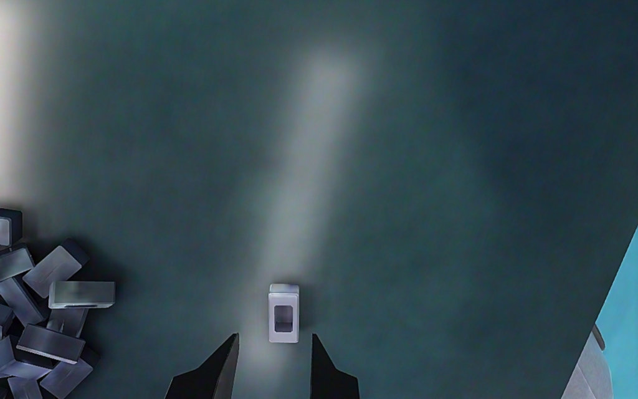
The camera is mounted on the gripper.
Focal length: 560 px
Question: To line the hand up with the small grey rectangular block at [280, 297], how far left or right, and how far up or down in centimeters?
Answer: 0.1 cm right / 0.7 cm up.

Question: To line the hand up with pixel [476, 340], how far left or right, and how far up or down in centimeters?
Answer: 7.2 cm right / 1.5 cm down.

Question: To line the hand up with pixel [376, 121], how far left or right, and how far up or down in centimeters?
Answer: 3.3 cm right / 6.7 cm up.

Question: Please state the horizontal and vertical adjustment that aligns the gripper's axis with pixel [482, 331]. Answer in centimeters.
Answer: 7.4 cm right / 1.1 cm down.

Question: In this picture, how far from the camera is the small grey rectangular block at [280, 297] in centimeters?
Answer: Around 19.4 cm.

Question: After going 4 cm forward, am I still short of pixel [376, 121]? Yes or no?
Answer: No.

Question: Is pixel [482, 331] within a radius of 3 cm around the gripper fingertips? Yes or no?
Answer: No.

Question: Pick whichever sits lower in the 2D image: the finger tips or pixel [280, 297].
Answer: The finger tips.

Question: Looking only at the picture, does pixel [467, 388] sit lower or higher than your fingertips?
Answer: Lower.

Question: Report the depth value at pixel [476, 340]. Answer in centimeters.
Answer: Around 20.8 cm.

